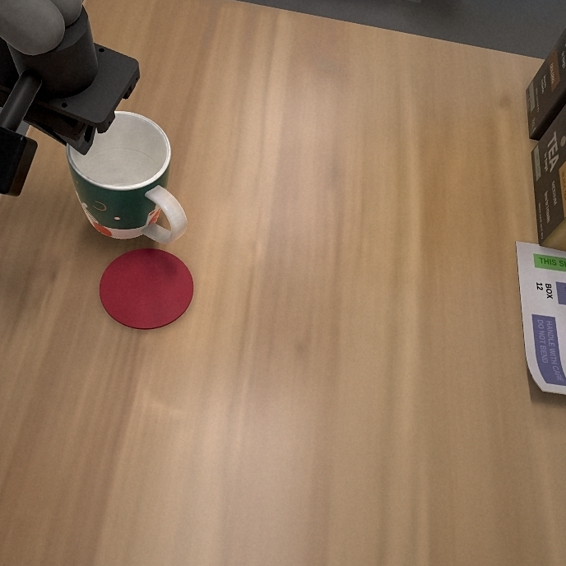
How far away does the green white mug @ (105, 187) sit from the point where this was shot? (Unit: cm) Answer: 49.2
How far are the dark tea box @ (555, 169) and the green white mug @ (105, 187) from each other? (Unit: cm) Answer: 48.0
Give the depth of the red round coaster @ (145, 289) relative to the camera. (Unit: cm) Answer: 56.6
